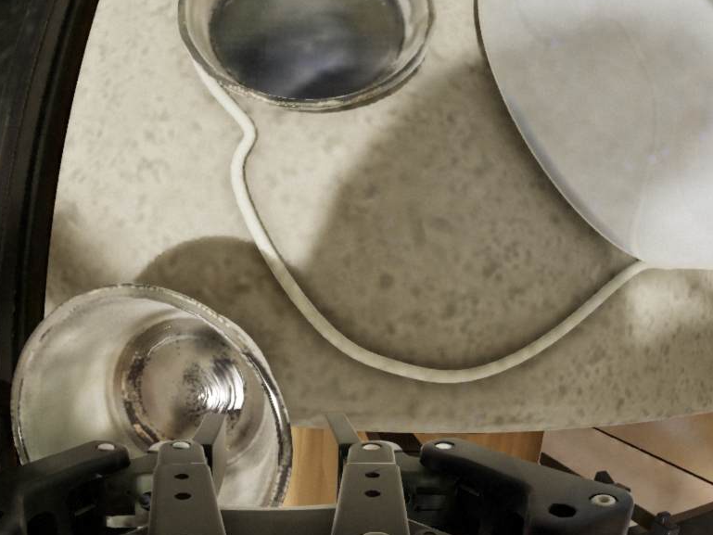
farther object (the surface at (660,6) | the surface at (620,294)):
the surface at (620,294)
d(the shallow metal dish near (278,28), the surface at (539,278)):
19.7 centimetres
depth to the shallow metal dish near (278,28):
21.6 centimetres
